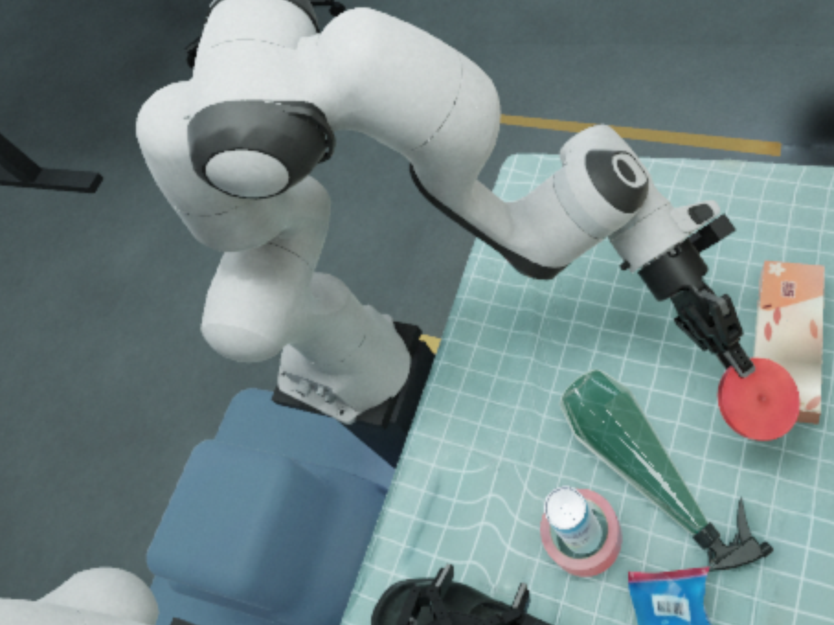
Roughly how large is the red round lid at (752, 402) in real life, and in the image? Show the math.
Physical size ≈ 10.0 cm
Endpoints: (722, 413), (797, 386)
Apparent size = √((797 − 722)² + (413 − 386)²) = 80 px
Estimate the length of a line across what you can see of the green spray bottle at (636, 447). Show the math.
Physical size ≈ 23.7 cm
Endpoints: (571, 382), (705, 516)
Apparent size = √((705 − 571)² + (516 − 382)²) = 190 px
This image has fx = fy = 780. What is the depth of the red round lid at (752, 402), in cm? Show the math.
Distance from the camera = focal length × physical size ÷ apparent size = 780 × 10.0 ÷ 80 = 97.5 cm
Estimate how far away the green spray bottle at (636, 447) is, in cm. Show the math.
Distance from the camera = focal length × physical size ÷ apparent size = 780 × 23.7 ÷ 190 = 97.3 cm
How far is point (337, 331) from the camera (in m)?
1.053
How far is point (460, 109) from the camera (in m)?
0.702
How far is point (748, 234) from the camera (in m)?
1.223
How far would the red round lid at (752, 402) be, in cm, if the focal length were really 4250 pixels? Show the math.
Distance from the camera = focal length × physical size ÷ apparent size = 4250 × 10.0 ÷ 80 = 531.2 cm
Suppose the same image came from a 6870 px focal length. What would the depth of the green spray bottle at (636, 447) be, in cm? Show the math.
Distance from the camera = focal length × physical size ÷ apparent size = 6870 × 23.7 ÷ 190 = 856.9 cm
